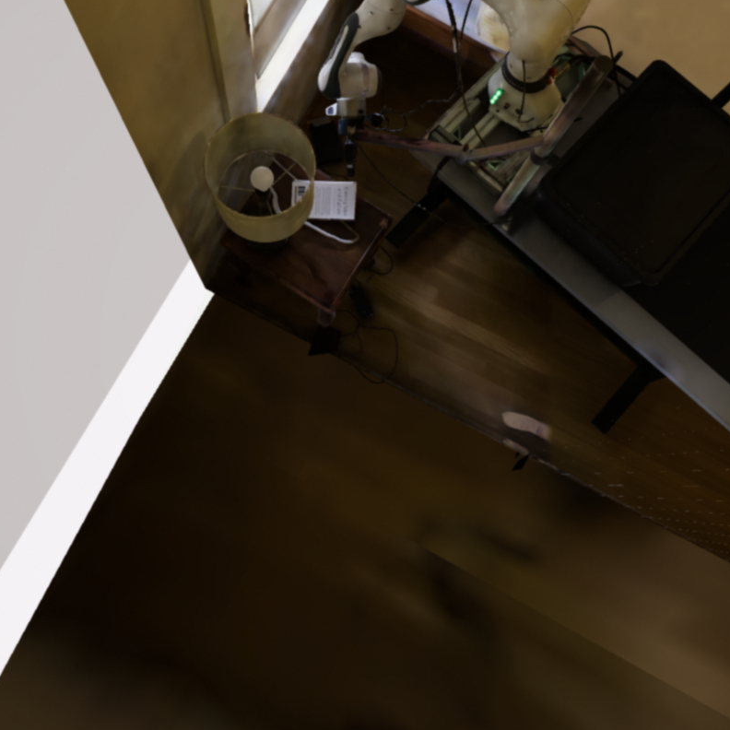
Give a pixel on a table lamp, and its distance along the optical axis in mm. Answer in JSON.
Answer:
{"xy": [276, 131], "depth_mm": 1950}

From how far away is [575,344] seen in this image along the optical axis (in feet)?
9.521

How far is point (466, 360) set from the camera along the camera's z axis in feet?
9.369

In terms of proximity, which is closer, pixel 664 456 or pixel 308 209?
pixel 308 209

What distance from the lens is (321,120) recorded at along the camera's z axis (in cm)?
291.5

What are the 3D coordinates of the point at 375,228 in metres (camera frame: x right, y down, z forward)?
(0.033, -0.430, 2.360)

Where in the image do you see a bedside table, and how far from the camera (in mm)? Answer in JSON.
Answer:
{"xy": [333, 267], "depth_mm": 2328}

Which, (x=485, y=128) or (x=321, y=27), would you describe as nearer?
(x=485, y=128)

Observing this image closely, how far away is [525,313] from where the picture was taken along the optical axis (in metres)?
2.902

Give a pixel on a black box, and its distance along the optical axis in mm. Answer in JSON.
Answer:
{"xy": [322, 143], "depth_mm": 2902}

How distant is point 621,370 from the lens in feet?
9.524

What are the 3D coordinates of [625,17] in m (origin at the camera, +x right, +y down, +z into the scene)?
(0.748, -1.001, 2.177)

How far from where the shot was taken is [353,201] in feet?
7.578

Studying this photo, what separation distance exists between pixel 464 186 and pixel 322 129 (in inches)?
40.50

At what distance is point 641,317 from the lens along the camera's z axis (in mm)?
2062

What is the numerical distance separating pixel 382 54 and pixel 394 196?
1.969 ft

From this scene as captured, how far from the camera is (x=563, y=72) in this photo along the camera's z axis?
6.738 ft

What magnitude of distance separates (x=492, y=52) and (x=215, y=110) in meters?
1.028

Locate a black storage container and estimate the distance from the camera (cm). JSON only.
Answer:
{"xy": [700, 175], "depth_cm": 195.9}

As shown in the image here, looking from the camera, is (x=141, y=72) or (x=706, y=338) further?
(x=706, y=338)

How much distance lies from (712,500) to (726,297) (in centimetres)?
107.1
